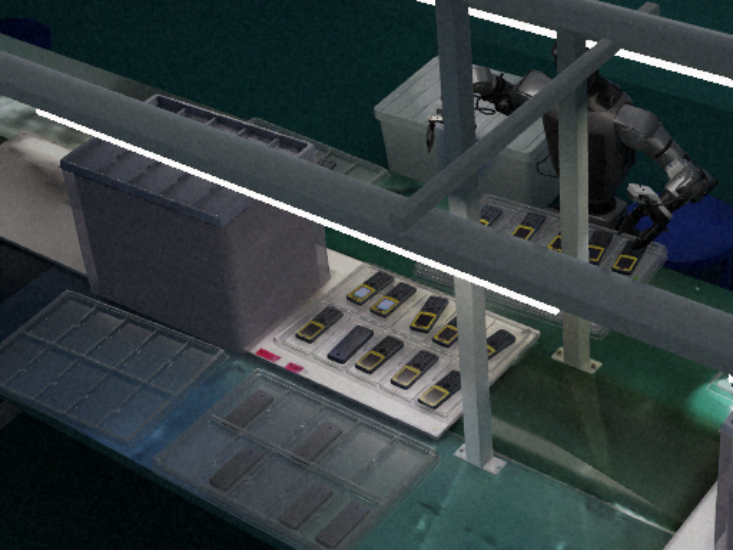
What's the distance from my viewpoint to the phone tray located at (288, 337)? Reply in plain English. The distance between the lens and the phone tray located at (288, 337) is 3.47 m.
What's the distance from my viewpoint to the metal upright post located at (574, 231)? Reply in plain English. The distance between the lens and the metal upright post located at (574, 231) is 3.10 m.
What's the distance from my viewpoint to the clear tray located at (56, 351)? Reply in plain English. The distance between the lens and the clear tray located at (56, 351) is 3.52 m.
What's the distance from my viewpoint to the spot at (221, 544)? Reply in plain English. The distance between the lens and the spot at (221, 544) is 4.03 m.
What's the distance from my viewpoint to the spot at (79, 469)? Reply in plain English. The distance between the lens and the spot at (79, 469) is 4.31 m.
